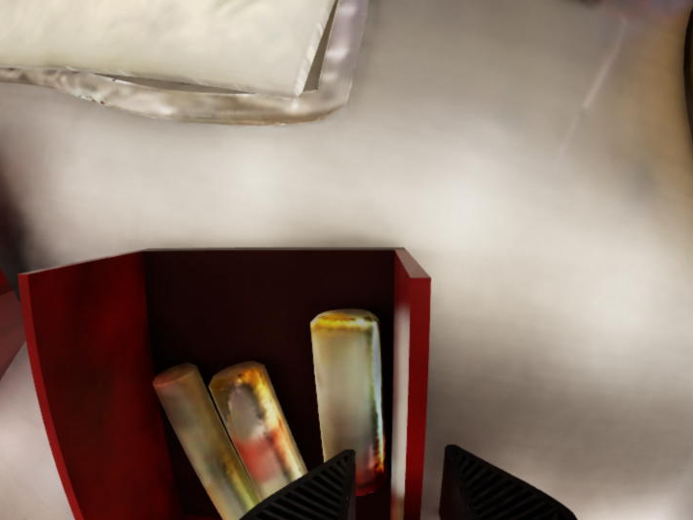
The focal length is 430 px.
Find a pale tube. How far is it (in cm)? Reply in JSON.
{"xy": [352, 384], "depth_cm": 12.8}
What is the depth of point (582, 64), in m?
0.15
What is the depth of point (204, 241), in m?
0.16
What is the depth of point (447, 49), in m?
0.15
